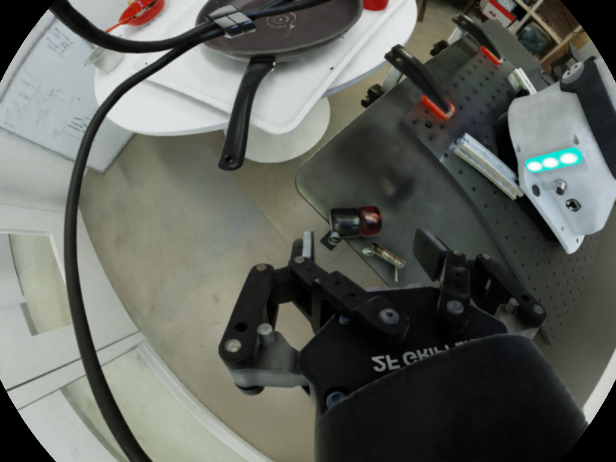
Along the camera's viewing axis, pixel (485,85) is 22.4 cm out.
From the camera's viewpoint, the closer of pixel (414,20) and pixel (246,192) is pixel (414,20).
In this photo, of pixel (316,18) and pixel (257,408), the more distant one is pixel (257,408).
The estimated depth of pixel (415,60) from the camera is 19.7 cm.
